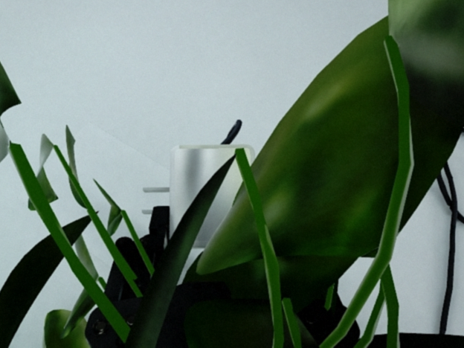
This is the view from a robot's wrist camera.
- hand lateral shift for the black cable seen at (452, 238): right 22.4 centimetres
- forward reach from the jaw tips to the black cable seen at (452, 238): 8.5 centimetres
